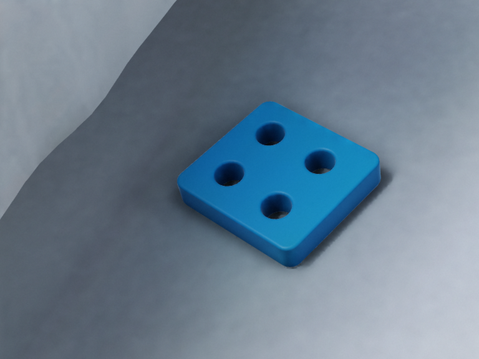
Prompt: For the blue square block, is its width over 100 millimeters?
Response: no

